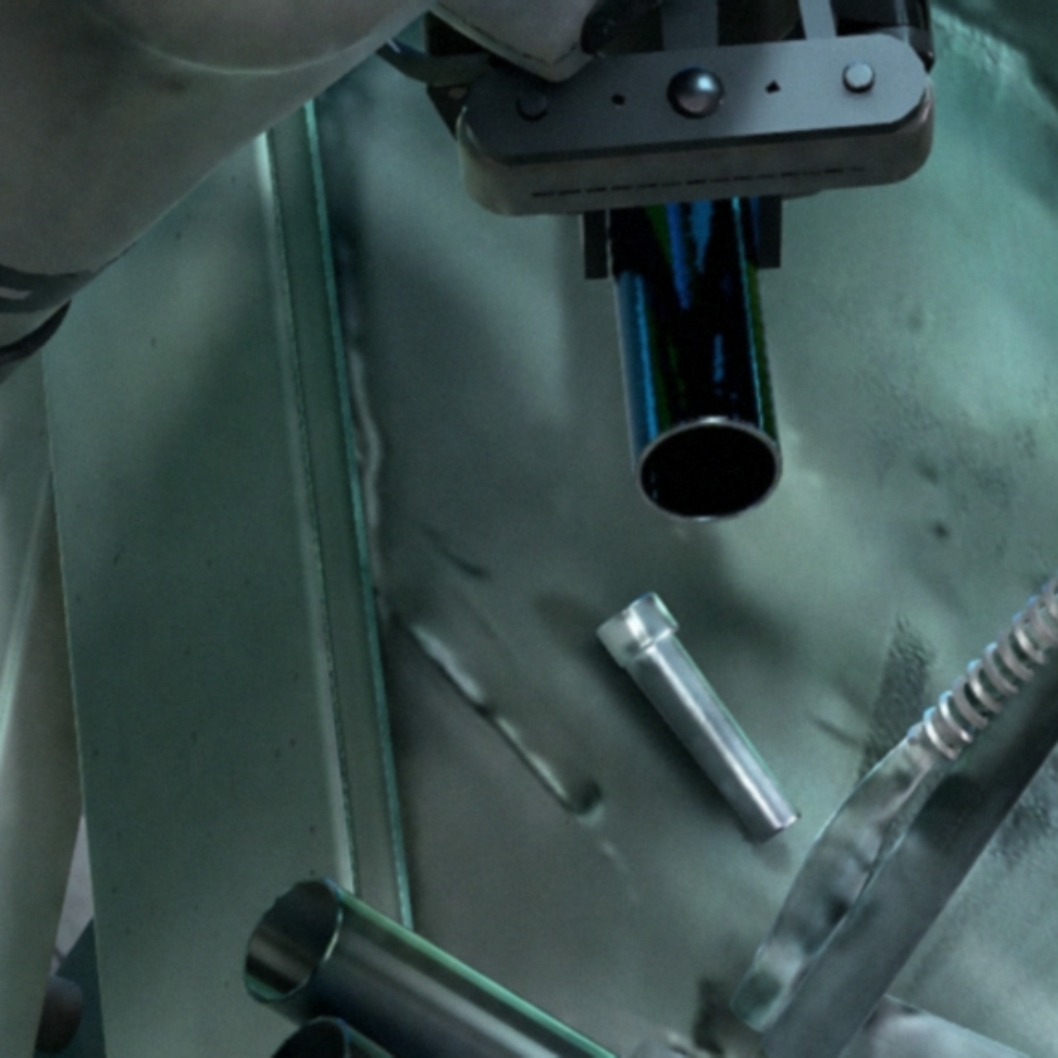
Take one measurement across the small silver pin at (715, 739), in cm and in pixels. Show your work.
True span ≈ 7.7 cm
Edge pixels: (623, 609), (781, 831)
Span in pixels = √((781 − 623)² + (831 − 609)²) = 272 px
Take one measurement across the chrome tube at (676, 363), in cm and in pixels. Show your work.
True span ≈ 4.1 cm
Edge pixels: (623, 369), (769, 354)
Span in pixels = √((769 − 623)² + (369 − 354)²) = 147 px
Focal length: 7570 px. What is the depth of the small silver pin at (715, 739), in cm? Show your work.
Depth = focal length × true span ÷ span in pixels = 7570 × 7.7 ÷ 272 = 214.3 cm
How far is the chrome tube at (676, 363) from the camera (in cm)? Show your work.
Depth = focal length × true span ÷ span in pixels = 7570 × 4.1 ÷ 147 = 211.1 cm
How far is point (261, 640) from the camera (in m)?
2.07
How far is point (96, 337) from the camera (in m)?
2.19
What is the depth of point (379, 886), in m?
1.99
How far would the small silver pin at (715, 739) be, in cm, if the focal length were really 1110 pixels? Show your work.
Depth = focal length × true span ÷ span in pixels = 1110 × 7.7 ÷ 272 = 31.4 cm
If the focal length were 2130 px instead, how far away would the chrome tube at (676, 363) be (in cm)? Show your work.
Depth = focal length × true span ÷ span in pixels = 2130 × 4.1 ÷ 147 = 59.4 cm
